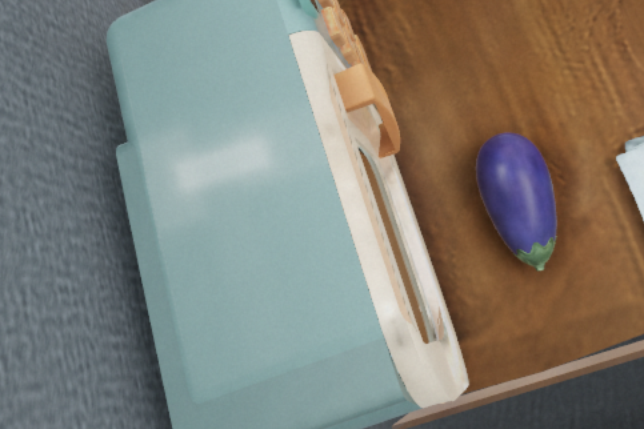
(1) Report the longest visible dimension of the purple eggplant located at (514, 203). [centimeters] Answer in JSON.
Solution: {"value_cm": 7.6}
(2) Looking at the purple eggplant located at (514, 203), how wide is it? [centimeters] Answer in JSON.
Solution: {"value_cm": 3.6}
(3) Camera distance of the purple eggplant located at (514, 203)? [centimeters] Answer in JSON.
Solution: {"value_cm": 35.2}
